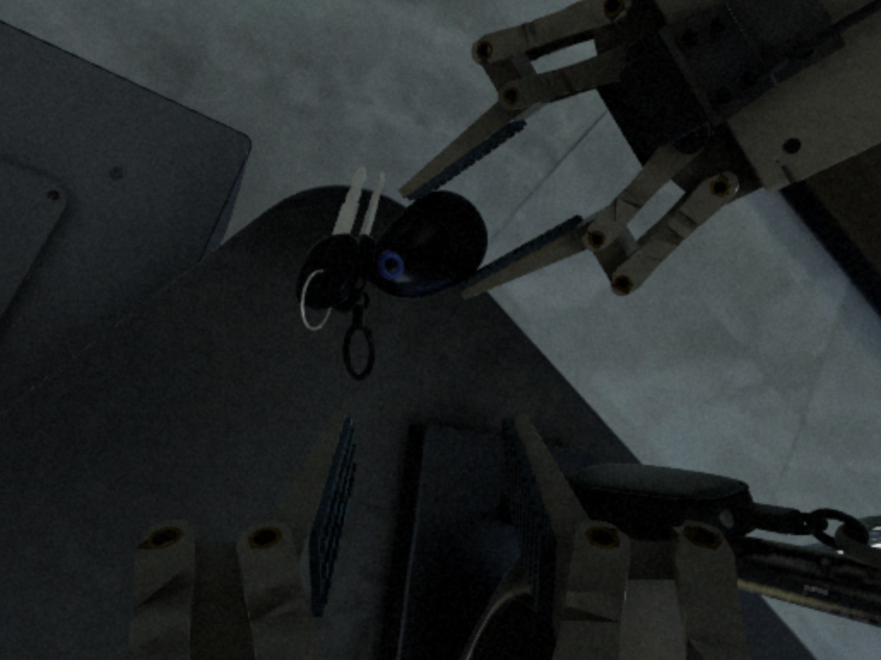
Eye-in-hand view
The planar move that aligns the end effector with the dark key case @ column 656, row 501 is 3.4 in to the right and 1.7 in down.
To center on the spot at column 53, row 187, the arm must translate left.
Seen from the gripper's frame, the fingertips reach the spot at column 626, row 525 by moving 3.2 in to the right, 2.3 in down and 1.6 in forward.
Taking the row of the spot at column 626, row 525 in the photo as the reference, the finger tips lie above it.
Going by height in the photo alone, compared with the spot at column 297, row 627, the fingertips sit higher.
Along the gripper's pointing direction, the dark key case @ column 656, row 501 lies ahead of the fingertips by 1.3 in.
